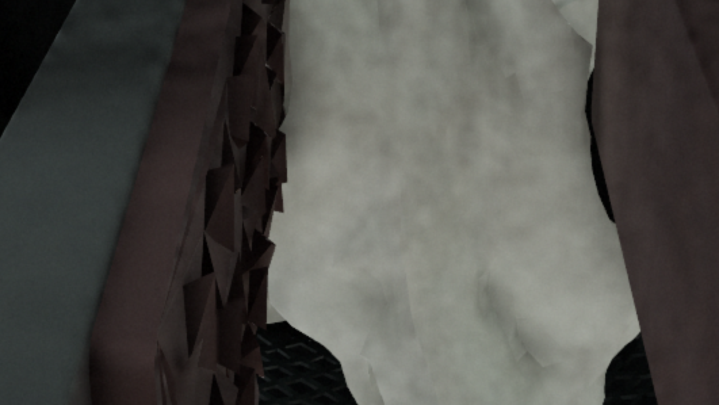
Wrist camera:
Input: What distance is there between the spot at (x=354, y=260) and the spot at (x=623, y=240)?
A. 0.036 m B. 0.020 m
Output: B. 0.020 m
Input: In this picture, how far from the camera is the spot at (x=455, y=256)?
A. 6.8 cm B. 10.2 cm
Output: B. 10.2 cm
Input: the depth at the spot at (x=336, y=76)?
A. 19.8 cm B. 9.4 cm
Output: B. 9.4 cm
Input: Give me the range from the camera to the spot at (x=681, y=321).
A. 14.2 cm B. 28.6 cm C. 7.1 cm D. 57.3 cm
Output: C. 7.1 cm
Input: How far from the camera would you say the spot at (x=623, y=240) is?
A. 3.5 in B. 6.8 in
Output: A. 3.5 in
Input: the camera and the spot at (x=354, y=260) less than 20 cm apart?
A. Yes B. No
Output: A. Yes
